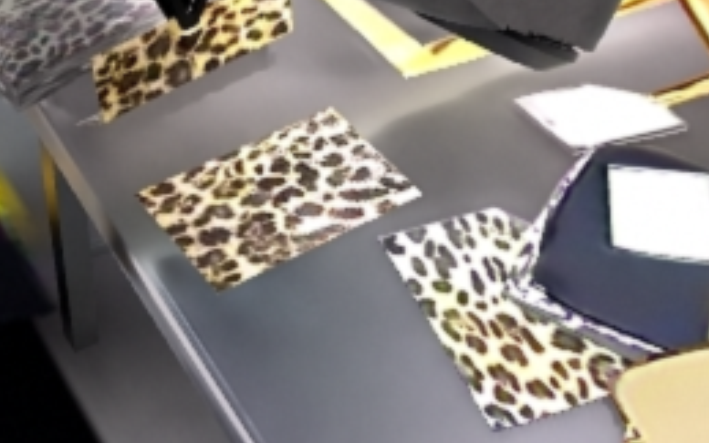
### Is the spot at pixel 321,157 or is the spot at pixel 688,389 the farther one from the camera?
spot at pixel 321,157

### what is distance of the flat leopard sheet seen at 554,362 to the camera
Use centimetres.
102.4

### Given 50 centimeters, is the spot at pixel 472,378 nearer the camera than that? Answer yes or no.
No.

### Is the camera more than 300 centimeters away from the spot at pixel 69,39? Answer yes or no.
No.

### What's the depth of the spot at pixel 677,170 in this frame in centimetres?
116.6

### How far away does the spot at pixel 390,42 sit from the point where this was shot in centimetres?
127.2

